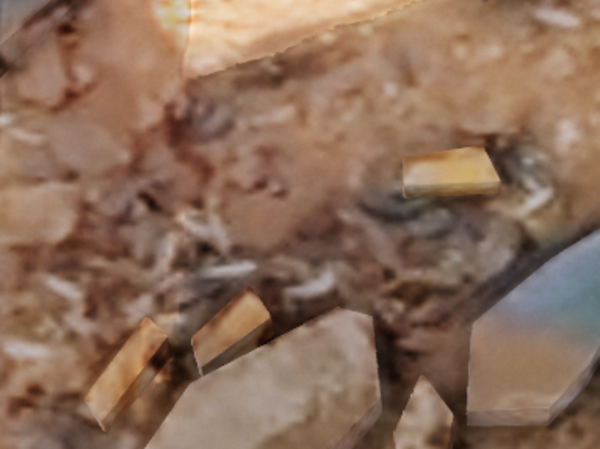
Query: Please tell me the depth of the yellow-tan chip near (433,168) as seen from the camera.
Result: around 488 millimeters
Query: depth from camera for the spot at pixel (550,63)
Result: around 503 millimeters
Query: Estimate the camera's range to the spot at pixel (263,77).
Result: around 507 millimeters
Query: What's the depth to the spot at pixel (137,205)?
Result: around 495 millimeters
